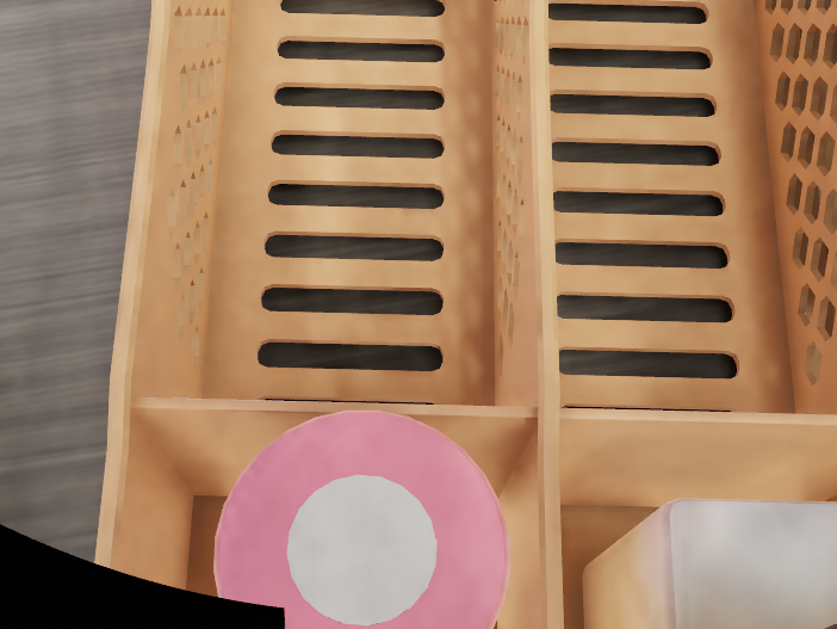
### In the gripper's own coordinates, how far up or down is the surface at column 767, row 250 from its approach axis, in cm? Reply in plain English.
For the arm to point straight at the surface at column 767, row 250, its up/down shift in the end effector's frame is 3.0 centimeters down.

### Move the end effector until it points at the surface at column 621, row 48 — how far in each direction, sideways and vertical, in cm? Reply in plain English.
To line the gripper up with the surface at column 621, row 48, it should move 7.2 centimeters to the right and 1.7 centimeters up.

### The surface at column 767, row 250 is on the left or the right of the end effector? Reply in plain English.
Horizontally, the surface at column 767, row 250 is offset from the gripper to the right.

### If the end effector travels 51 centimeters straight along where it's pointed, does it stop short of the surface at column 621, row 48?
No

